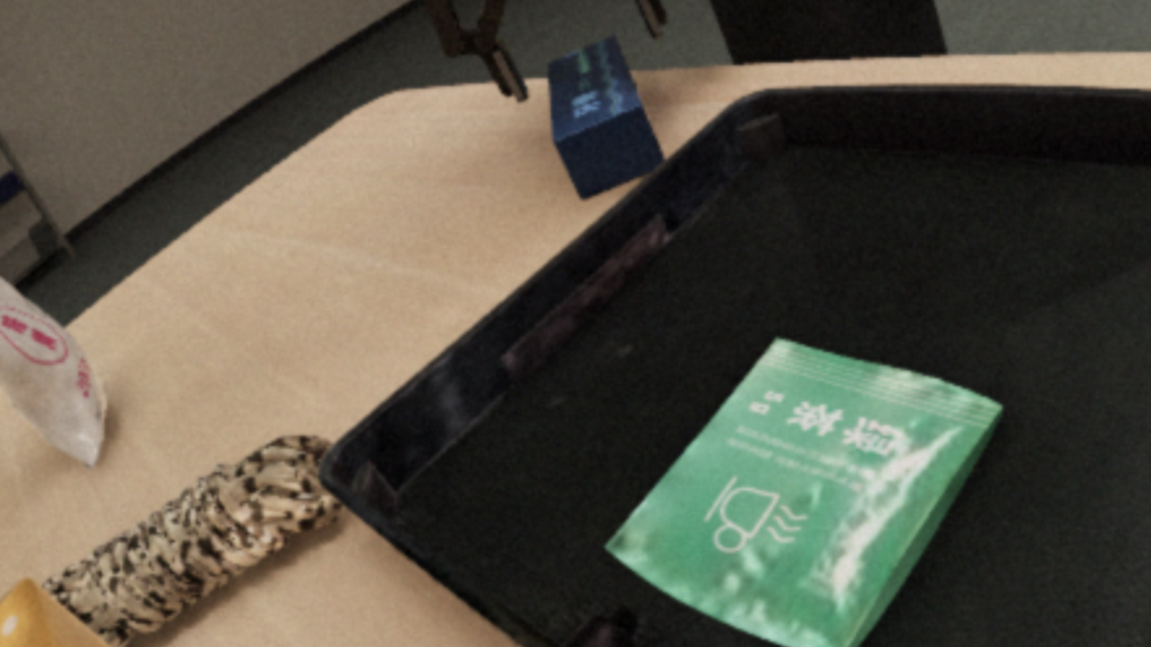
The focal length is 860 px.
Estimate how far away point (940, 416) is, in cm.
23.8
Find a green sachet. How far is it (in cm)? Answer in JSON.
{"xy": [763, 512], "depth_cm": 23.2}
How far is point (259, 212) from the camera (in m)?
0.72
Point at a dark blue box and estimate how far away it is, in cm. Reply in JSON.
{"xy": [606, 152], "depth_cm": 46.7}
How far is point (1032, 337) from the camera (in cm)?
25.8
